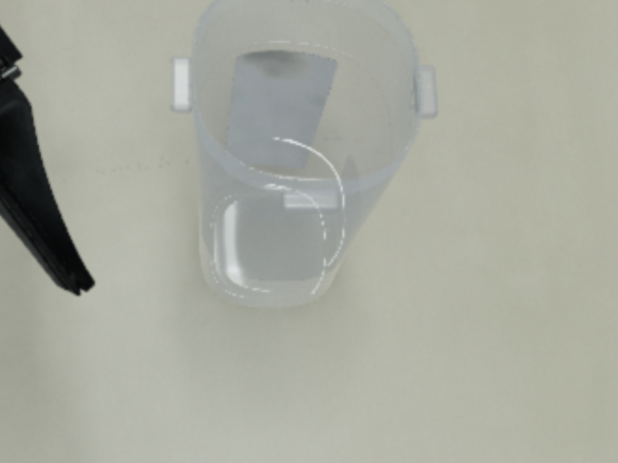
Give me the depth of point x=319, y=389. Answer: 49.7 cm
Give me the depth of the clear plastic pitcher @ x=287, y=54. Answer: 42.2 cm
Which lies at a shorter distance from the camera: point x=617, y=188 or point x=32, y=155? Answer: point x=32, y=155
Can you tell how far point x=131, y=432 is from the camera? Answer: 48.1 cm
distance from camera to point x=604, y=144? Answer: 55.9 cm
How far from the camera would you say point x=607, y=51 is? Answer: 57.9 cm
camera to point x=512, y=92 distance pls Answer: 56.3 cm
